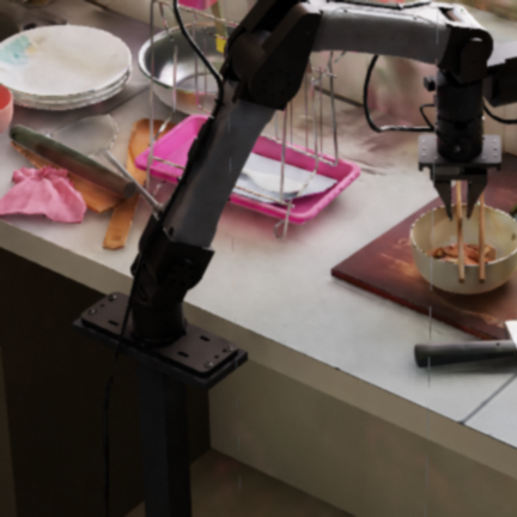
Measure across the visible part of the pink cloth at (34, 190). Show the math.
Real size ≈ 9.5 cm
Edge pixels: (10, 188), (81, 196)
Size in the image = √((81 - 10)² + (196 - 188)²) = 71 px
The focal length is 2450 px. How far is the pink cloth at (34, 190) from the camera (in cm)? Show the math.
Depth = focal length × real size / size in the image = 2450 × 9.5 / 71 = 327.8 cm
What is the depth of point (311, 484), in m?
3.919
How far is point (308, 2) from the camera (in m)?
2.806
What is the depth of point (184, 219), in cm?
286.4
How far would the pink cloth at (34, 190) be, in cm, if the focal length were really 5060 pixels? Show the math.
Depth = focal length × real size / size in the image = 5060 × 9.5 / 71 = 677.0 cm
